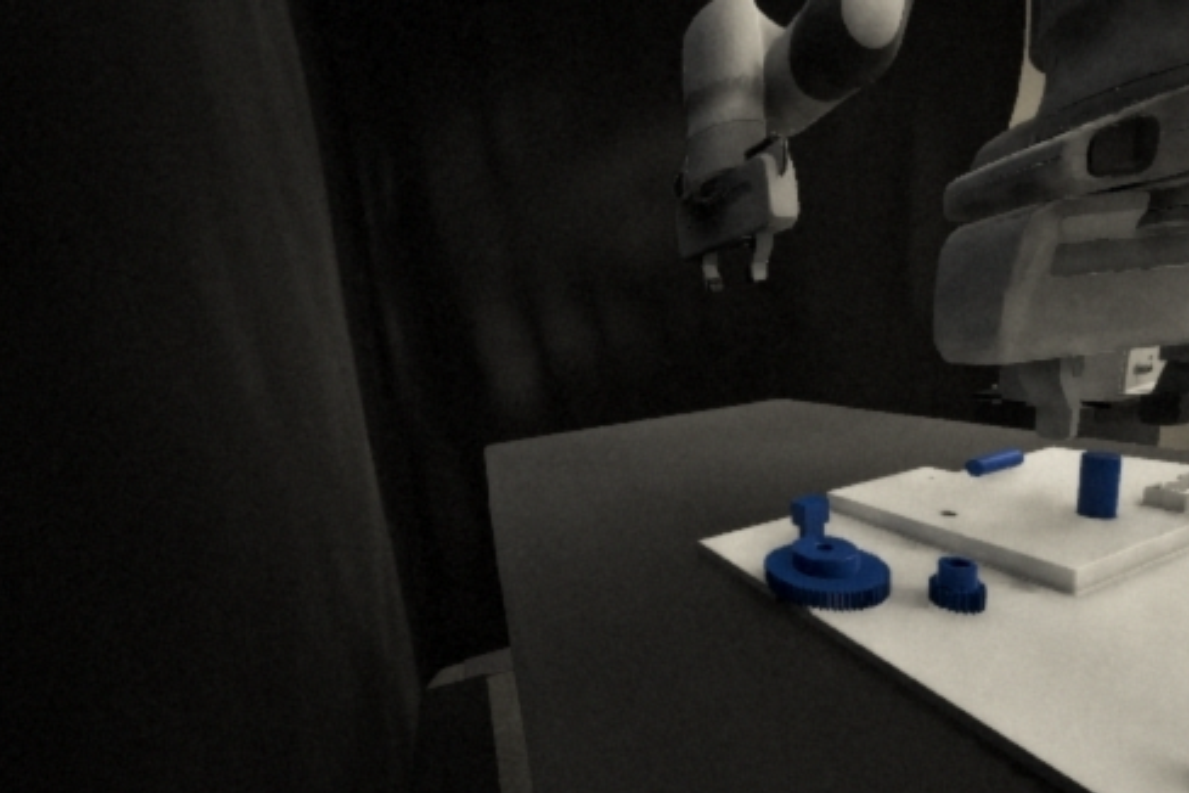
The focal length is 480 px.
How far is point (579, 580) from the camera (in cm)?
31.7
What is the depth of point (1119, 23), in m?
0.219
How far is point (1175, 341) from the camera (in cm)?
24.6
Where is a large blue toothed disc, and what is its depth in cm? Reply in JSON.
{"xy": [859, 580], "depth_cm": 24.8}
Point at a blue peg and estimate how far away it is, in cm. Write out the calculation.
Location: (1105, 470)
Edges: (1096, 517), (1101, 452)
Span in the image = sqrt((1101 - 1096)**2 + (517 - 452)**2) = 65 px
Physical span ~ 3.8 cm
Distance from the camera = focal length * physical span / span in the image = 480 * 3.8 / 65 = 28.1 cm
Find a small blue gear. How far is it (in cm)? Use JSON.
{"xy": [964, 592], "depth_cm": 22.6}
